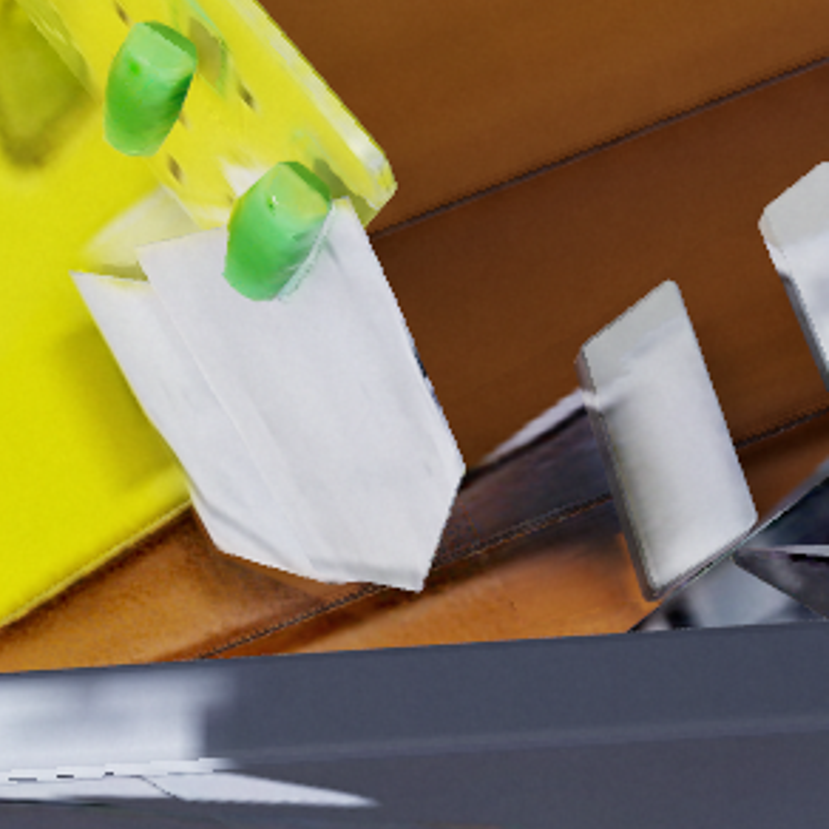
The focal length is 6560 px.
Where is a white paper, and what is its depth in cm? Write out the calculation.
Position in the image: (308, 441)
Edge pixels: (205, 230), (367, 581)
Size in pixels = sqrt((367 - 205)**2 + (581 - 230)**2) = 387 px
Real size ~ 8.4 cm
Depth = focal length * real size / size in pixels = 6560 * 8.4 / 387 = 142.4 cm
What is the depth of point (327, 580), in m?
1.421
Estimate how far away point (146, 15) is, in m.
1.361
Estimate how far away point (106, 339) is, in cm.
144.0
